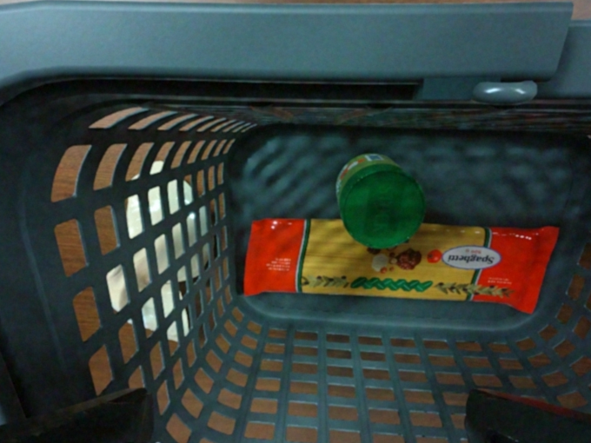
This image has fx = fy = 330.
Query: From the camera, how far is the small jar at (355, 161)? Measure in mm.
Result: 302
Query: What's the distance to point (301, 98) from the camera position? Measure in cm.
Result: 8.6
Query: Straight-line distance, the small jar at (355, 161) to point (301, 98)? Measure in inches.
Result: 8.8
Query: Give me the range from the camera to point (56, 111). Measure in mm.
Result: 100
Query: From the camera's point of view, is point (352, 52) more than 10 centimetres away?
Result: Nope
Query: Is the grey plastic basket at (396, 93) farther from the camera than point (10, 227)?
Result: Nope
